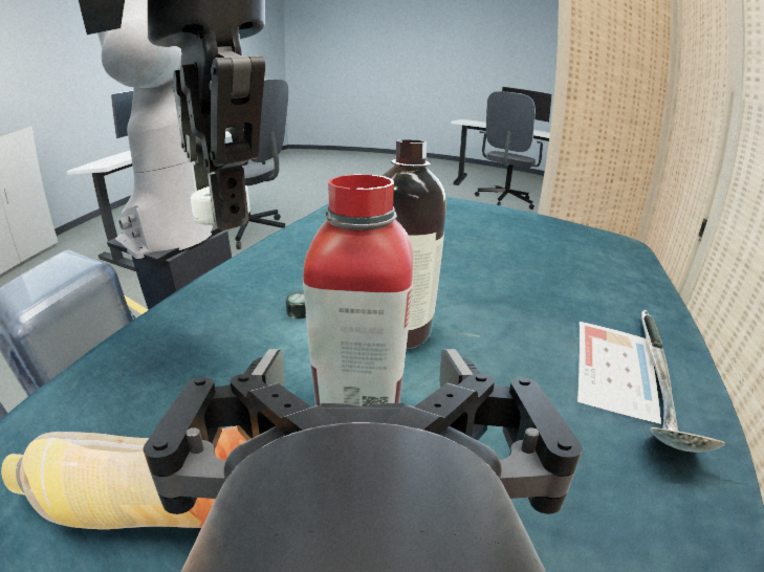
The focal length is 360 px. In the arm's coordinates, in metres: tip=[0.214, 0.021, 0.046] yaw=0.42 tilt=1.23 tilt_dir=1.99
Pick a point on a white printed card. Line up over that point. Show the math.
White printed card: pixel (615, 368)
Spot straight below the gripper: (361, 455)
Error right in the picture ≈ 0.266 m
Error up in the picture ≈ 0.076 m
Picture right, in the arm's axes = (cos(yaw), sin(yaw)) = (cos(0.42), sin(0.42)) = (0.913, 0.408)
Picture up, in the arm's axes = (-sin(yaw), cos(yaw)) = (-0.408, 0.913)
Move = error right × picture right + error up × picture up = 0.266 × (0.913, 0.408) + 0.076 × (-0.408, 0.913) = (0.212, 0.178) m
New position = tip + move = (0.214, 0.021) + (0.212, 0.178) = (0.426, 0.199) m
Length of the move = √(0.212² + 0.178²) = 0.277 m
Lined up already (within 0.02 m)? 0.277 ≥ 0.02, so no
